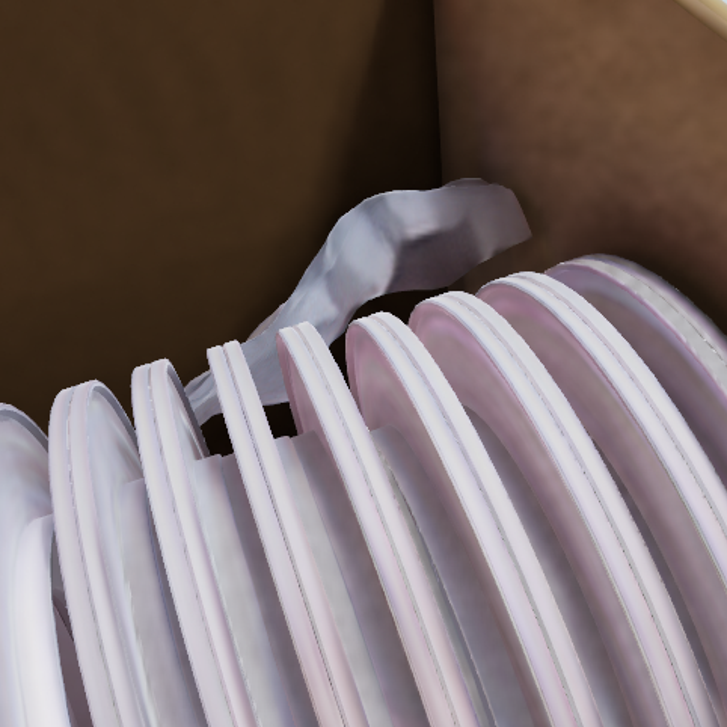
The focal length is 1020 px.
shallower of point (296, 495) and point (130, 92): point (296, 495)
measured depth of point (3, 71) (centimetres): 33.3
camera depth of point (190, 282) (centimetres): 42.9
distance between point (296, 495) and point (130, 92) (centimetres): 17.4
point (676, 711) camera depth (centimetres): 18.6
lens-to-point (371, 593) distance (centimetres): 23.3
